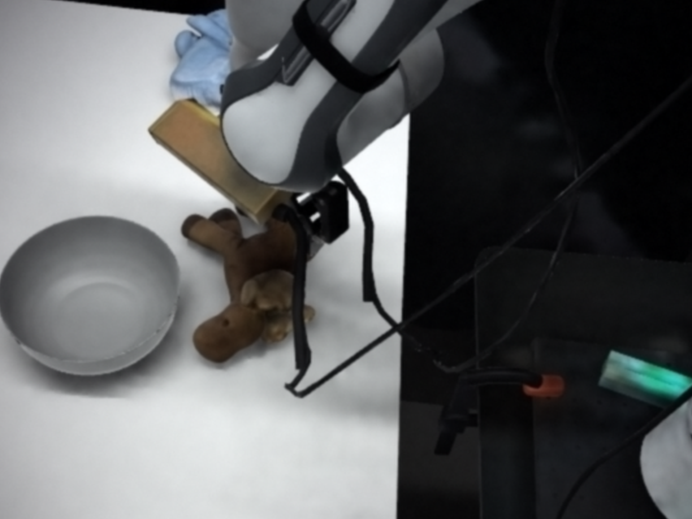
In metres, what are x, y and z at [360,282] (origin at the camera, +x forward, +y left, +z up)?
(1.015, -0.016, -0.025)

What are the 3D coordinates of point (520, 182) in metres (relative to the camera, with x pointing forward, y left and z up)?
(1.761, -0.326, 0.143)

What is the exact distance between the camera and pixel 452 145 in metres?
1.679

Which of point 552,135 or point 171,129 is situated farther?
point 552,135

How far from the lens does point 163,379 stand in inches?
36.60

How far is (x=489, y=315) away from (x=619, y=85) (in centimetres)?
71.8

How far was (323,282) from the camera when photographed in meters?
1.012

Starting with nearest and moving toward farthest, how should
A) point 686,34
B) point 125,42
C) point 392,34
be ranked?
1. point 392,34
2. point 125,42
3. point 686,34

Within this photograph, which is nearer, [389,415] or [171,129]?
[171,129]

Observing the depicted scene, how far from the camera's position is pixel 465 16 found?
4.803ft

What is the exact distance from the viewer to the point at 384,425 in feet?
3.005

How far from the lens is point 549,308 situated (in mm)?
998

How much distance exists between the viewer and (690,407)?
777 mm

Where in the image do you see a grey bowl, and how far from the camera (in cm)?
(103, 301), 97.3 cm

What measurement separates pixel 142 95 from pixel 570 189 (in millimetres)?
730

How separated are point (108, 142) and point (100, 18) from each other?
218 millimetres

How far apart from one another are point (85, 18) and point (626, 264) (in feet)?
2.432

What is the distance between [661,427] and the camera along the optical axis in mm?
848
